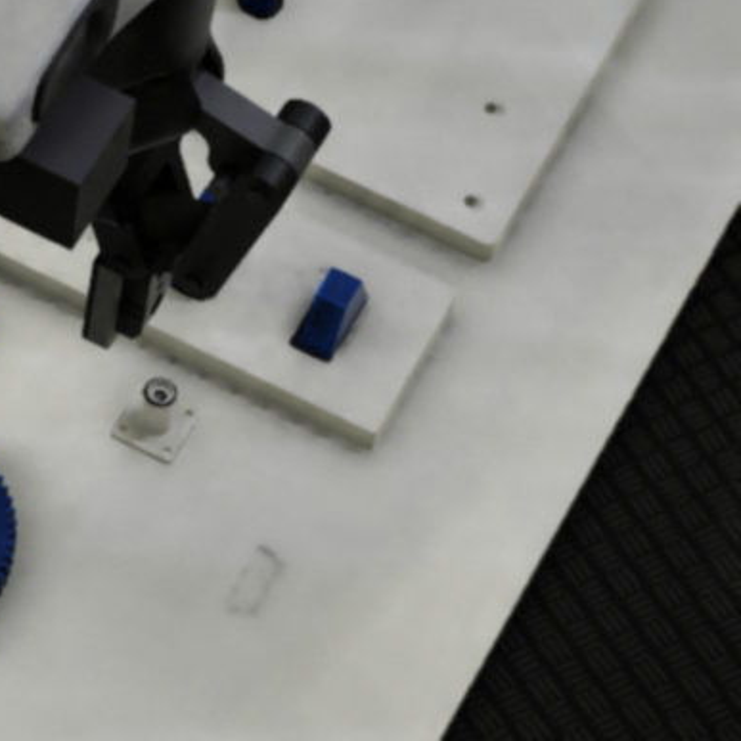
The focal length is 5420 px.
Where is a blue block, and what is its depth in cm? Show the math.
Location: (320, 334)
Endpoints: (314, 350), (351, 275)
Span in pixels = √((351 − 314)² + (350 − 275)²) = 84 px
Physical span ≈ 2.2 cm
Distance from the camera = focal length × physical span ÷ span in pixels = 5420 × 2.2 ÷ 84 = 142.0 cm
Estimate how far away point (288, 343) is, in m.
1.37
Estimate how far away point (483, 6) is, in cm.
143.2
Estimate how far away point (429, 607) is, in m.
1.34
